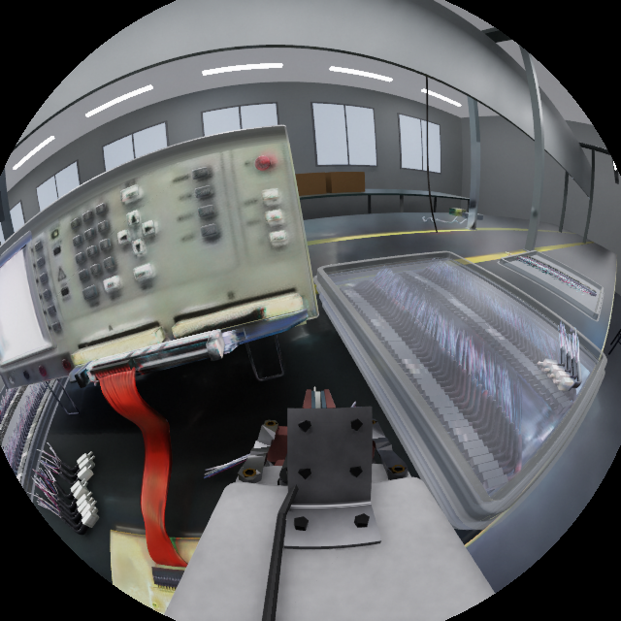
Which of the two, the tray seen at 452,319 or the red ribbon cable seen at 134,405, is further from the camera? The tray.
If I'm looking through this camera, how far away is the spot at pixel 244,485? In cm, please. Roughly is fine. 7 centimeters.
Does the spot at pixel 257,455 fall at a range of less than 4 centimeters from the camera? No.
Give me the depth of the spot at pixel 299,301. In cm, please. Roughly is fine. 16 centimeters.
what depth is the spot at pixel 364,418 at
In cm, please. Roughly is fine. 7 centimeters.
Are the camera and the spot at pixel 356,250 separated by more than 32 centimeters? Yes.
